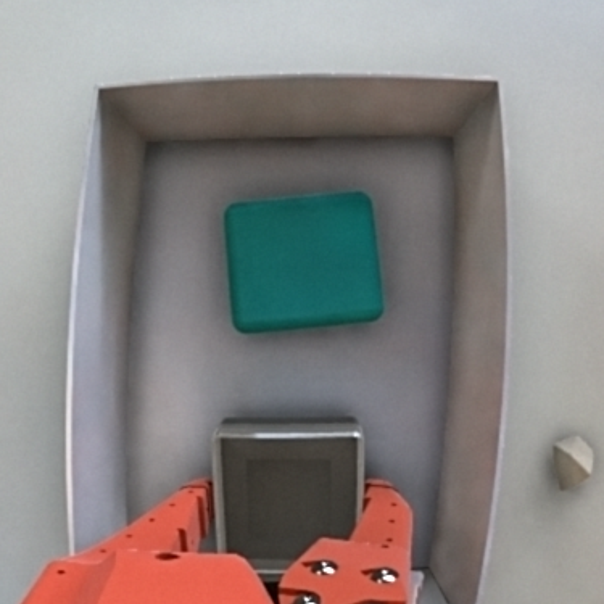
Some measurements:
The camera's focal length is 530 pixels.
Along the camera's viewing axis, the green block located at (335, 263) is 163 millimetres out.
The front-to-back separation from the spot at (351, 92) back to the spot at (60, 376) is 38 millimetres.
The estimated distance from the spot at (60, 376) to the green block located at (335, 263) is 106 millimetres.
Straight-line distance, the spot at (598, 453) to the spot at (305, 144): 163 millimetres.
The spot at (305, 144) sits 179 millimetres from the camera.
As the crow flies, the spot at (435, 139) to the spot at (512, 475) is 126 millimetres.
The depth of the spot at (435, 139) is 180 millimetres.
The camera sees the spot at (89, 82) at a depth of 180 millimetres.
